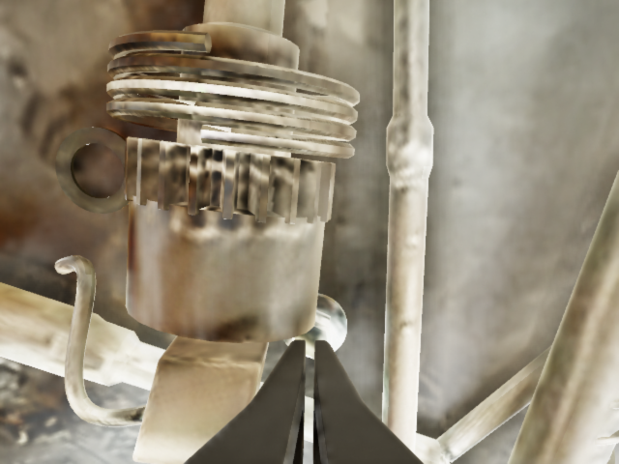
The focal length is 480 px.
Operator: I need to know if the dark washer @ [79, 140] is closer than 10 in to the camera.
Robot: Yes.
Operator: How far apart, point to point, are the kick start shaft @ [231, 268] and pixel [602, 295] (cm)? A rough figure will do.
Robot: They're about 7 cm apart.
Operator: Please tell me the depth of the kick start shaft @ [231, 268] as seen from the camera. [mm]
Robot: It's about 82 mm away.
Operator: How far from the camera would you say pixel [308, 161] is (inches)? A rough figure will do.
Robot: It's roughly 3 in from the lens.
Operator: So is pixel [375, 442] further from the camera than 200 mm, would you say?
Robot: No.
